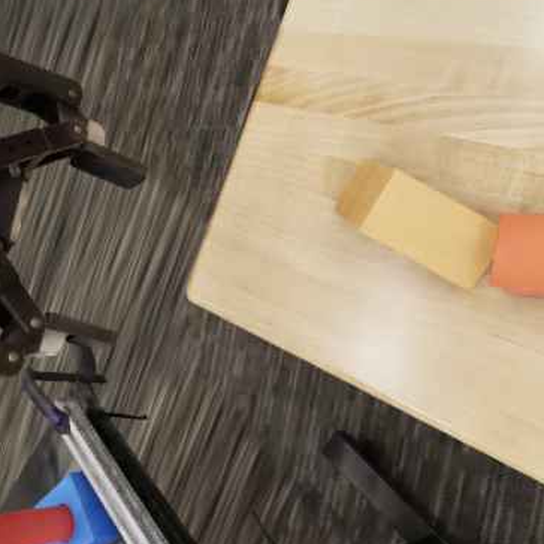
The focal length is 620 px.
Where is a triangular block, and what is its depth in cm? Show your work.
Pixel: (387, 221)
Edge pixels: (402, 255), (437, 189)
Size in the image = sqrt((437 - 402)^2 + (255 - 189)^2) = 75 px
True size ≈ 3.8 cm
Distance from the camera = focal length * true size / size in the image = 620 * 3.8 / 75 = 31.4 cm
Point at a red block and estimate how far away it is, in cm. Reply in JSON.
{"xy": [537, 266], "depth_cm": 28.4}
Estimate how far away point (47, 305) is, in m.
2.246
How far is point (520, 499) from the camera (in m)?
1.163
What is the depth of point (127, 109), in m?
2.060
